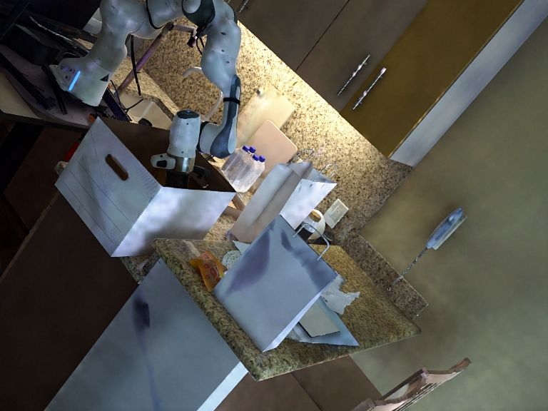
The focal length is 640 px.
How far is the point at (351,210) from me, looking through this camera, in metres?
The camera is 2.79 m from the point at (351,210).
Figure out the depth difference between the point at (496,355) and the closer snack packet at (211,266)
(in metres)
It's 0.66 m farther away.
Which one is more in the foreground, the point at (276,29) or the point at (350,330)?
The point at (350,330).
Which is farther out, the point at (213,36) or the point at (495,409)?
Probably the point at (495,409).
What is the distance between the camera and the paper bag at (287,192), in metres?
The depth is 2.26 m.
